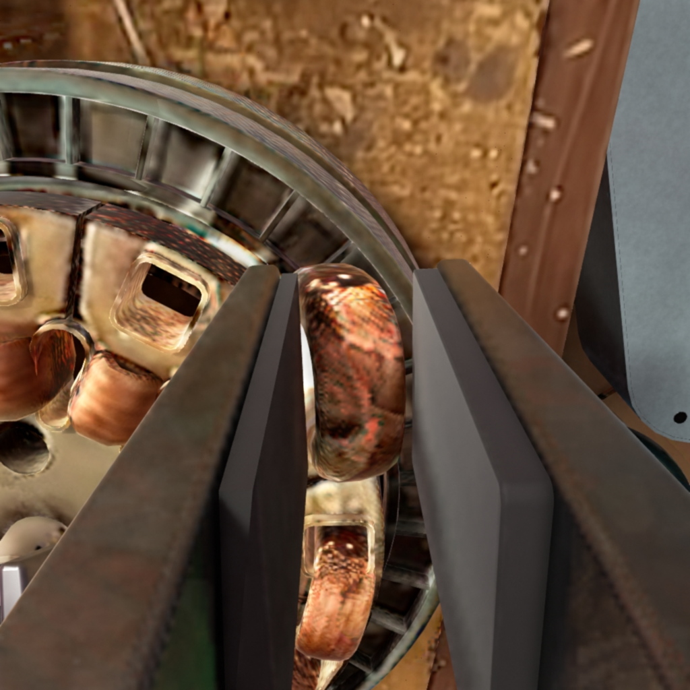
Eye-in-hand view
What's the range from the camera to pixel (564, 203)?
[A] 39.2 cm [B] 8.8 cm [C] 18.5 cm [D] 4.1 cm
C
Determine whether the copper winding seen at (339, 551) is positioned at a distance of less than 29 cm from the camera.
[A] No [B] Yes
B
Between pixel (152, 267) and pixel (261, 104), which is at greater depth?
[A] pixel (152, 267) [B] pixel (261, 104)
B
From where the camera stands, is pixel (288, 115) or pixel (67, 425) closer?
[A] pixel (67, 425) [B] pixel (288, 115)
A
